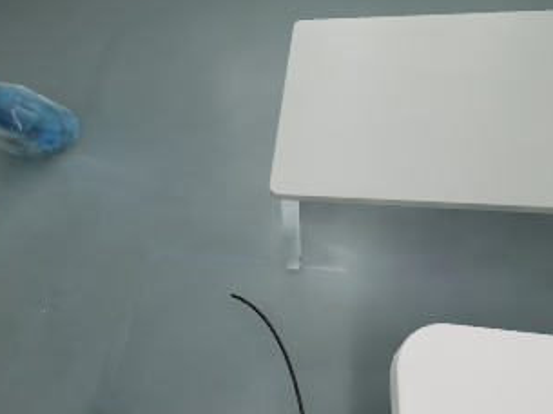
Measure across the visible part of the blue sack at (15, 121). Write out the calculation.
Physical size ≈ 22.7 cm
Endpoints: (4, 148), (30, 89)
Size in the image = √((30 − 4)² + (148 − 89)²) = 64 px
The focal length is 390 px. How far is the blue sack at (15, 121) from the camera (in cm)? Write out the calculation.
Distance from the camera = focal length × physical size / size in the image = 390 × 22.7 / 64 = 138.3 cm
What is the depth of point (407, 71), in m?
0.856
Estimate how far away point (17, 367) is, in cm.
106.6
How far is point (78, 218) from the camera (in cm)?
130.3
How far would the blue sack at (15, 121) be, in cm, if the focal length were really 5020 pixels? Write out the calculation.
Distance from the camera = focal length × physical size / size in the image = 5020 × 22.7 / 64 = 1780.5 cm
